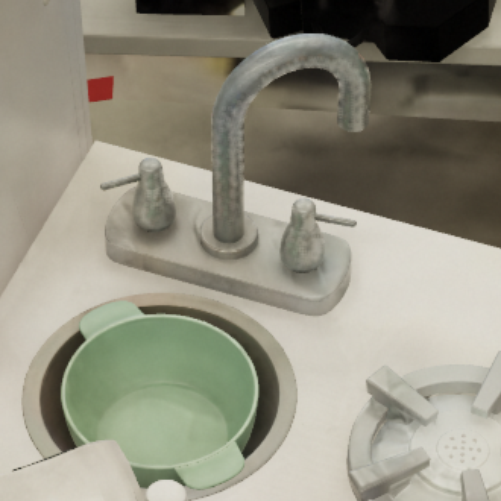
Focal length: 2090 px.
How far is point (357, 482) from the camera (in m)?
1.196
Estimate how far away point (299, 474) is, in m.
1.227
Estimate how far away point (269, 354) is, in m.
1.279
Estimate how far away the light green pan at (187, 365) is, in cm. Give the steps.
Physical size ≈ 12.1 cm
Edge pixels: (63, 376), (253, 424)
Size in pixels = √((253 − 63)² + (424 − 376)²) = 196 px
Distance = focal length × physical size ÷ size in pixels = 2090 × 12.1 ÷ 196 = 129.0 cm
